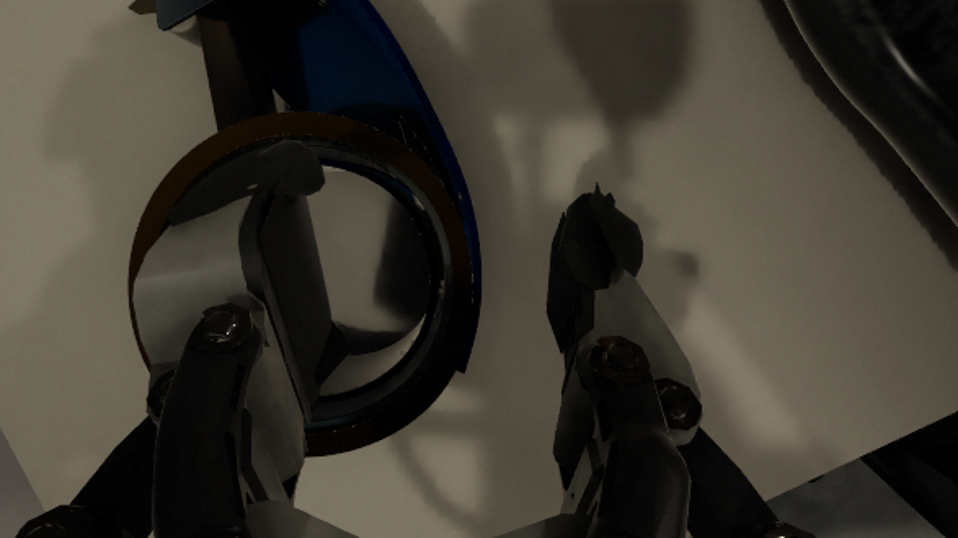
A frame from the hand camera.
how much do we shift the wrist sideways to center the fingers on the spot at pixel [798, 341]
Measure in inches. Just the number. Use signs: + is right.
5.0
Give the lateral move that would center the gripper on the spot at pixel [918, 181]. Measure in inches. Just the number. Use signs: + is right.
6.5
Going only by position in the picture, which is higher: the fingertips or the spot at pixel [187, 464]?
the fingertips
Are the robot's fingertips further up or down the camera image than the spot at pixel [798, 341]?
up
